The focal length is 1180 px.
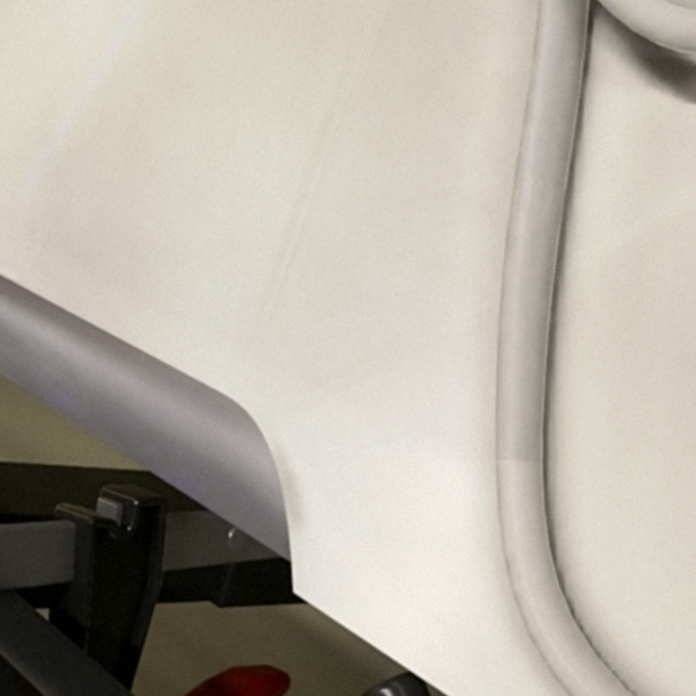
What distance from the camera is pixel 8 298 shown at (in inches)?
15.31

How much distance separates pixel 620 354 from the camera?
9.05 inches

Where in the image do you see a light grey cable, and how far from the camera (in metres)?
(537,213), 0.233 metres

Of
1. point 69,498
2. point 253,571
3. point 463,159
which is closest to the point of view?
point 463,159

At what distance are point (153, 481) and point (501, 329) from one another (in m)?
0.52

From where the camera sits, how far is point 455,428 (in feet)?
0.84

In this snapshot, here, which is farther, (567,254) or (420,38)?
(420,38)

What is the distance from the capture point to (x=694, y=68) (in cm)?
22.7

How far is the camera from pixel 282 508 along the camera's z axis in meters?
0.30

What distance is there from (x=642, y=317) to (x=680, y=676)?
0.07m

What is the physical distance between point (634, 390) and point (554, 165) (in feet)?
0.16

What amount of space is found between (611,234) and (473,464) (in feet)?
0.19

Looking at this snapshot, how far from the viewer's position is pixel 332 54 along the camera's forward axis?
0.979 feet

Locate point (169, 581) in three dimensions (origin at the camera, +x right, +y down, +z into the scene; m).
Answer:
(-0.100, 0.132, 0.671)

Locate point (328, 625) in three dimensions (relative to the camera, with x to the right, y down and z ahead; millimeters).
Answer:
(-20, 294, 1246)

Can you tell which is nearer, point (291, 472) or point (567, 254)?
point (567, 254)

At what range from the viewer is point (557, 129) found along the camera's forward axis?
235mm

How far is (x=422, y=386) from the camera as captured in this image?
26.4 centimetres
